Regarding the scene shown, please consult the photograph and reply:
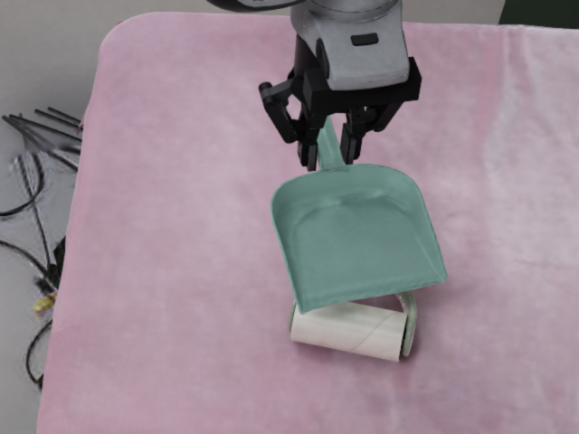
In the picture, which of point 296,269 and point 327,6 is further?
point 296,269

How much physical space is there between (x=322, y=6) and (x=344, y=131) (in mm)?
197

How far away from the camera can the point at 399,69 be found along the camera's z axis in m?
1.21

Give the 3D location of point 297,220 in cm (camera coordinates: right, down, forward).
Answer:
(0.7, 0.3, 138.5)

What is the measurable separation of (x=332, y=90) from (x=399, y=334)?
0.26 meters

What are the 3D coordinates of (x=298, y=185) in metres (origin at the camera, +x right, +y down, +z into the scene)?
(0.008, -0.028, 1.382)

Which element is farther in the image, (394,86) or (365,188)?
(365,188)

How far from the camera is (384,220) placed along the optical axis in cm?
139.0

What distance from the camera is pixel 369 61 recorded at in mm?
1206

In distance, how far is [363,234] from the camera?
1378 mm

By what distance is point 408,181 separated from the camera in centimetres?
138.9

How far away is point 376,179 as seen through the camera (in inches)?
55.16

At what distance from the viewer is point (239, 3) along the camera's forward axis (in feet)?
3.80

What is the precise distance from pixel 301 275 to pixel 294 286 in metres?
0.02

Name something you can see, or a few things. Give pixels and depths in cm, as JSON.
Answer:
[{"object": "cream cylindrical roll", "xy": [345, 330], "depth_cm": 138.2}, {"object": "green dustpan", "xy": [342, 249], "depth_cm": 136.6}]

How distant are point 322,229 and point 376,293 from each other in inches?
3.29

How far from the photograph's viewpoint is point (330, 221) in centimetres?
138.6
